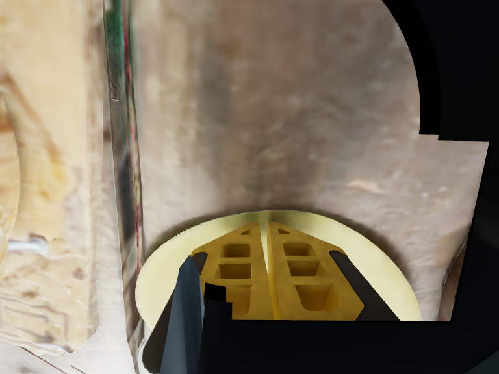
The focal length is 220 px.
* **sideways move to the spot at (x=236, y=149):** left: 12 millimetres
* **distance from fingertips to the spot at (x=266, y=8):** 86 millimetres
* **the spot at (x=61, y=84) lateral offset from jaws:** left: 74 millimetres
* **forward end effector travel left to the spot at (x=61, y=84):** 12 millimetres
